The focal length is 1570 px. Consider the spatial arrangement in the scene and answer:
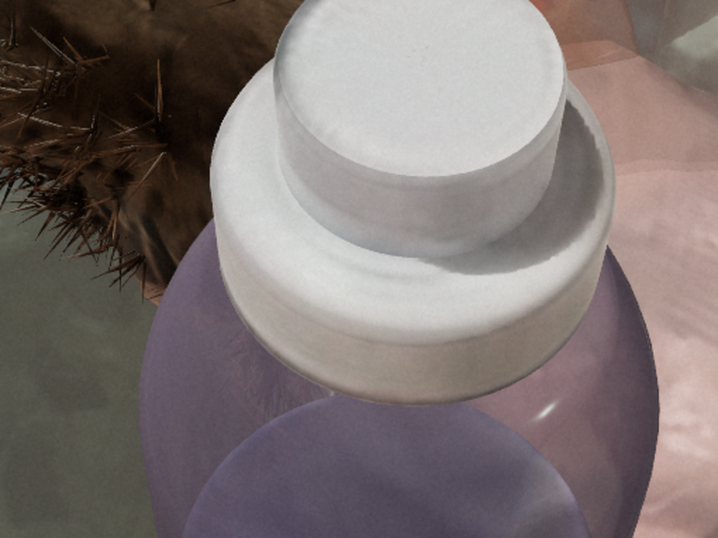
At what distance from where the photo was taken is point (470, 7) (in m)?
0.165

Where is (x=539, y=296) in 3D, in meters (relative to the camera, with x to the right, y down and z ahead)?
(0.019, 0.003, 0.166)

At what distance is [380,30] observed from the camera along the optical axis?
0.163 meters

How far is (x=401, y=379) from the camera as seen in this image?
0.170 meters

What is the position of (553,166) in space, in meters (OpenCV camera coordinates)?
(0.021, -0.011, 0.171)

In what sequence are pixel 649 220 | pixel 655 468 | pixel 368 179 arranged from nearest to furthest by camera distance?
pixel 368 179, pixel 655 468, pixel 649 220

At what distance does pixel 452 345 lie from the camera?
165 mm

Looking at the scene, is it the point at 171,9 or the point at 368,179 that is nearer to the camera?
the point at 368,179

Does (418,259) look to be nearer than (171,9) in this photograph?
Yes

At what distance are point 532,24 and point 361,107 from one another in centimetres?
2.1

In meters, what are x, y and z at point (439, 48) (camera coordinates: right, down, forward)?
(0.008, -0.023, 0.162)

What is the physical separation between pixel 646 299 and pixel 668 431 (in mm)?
41

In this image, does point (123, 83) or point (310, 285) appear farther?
point (123, 83)

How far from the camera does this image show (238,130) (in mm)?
176

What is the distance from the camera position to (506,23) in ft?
0.537

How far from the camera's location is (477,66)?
0.160 m

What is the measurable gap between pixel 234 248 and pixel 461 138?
0.098 feet

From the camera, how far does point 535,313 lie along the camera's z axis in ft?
0.545

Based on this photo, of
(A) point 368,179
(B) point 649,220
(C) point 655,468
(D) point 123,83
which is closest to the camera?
(A) point 368,179

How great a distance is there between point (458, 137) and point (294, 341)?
0.031 m

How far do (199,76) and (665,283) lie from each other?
151 mm

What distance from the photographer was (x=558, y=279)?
0.166 metres
